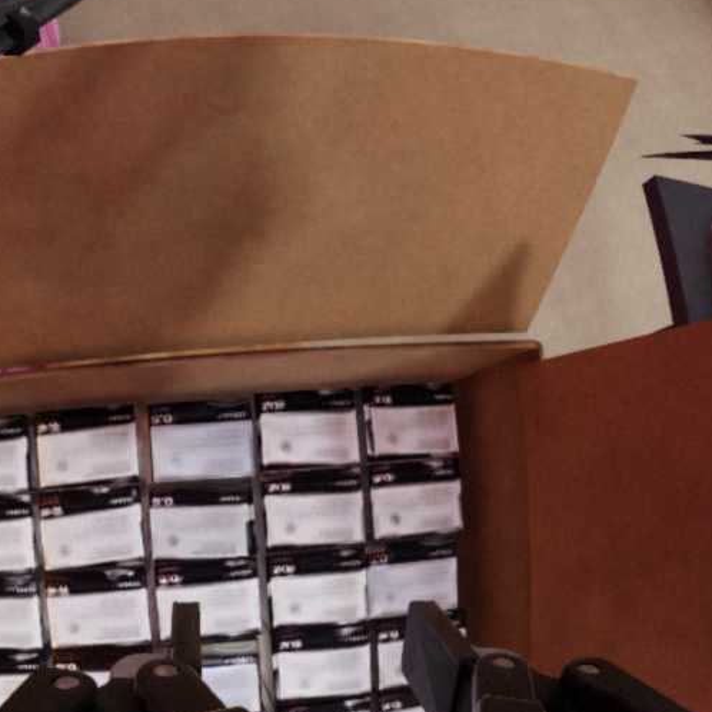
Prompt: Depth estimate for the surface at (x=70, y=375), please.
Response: 21.8 centimetres.

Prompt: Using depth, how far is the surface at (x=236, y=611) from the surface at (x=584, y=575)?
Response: 16.0 centimetres.

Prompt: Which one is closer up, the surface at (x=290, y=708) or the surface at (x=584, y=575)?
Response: The surface at (x=584, y=575).

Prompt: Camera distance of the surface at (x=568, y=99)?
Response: 18.9 centimetres.

